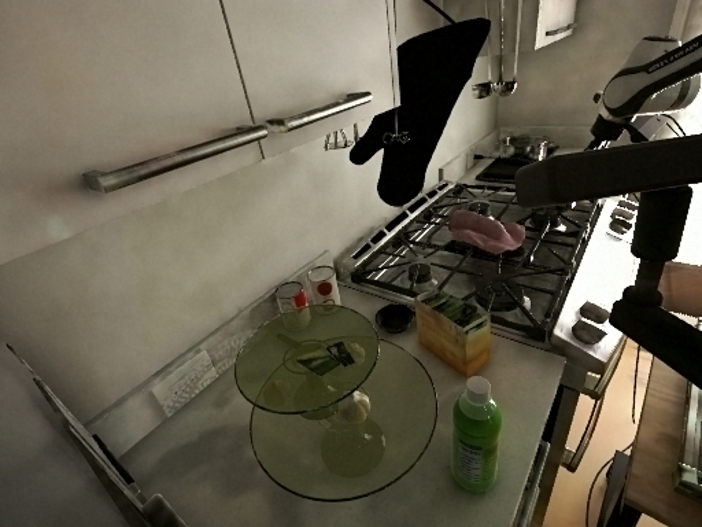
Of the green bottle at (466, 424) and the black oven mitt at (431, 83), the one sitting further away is the black oven mitt.
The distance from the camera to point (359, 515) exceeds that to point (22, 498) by 419 millimeters.
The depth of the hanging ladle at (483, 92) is 1242 millimeters.
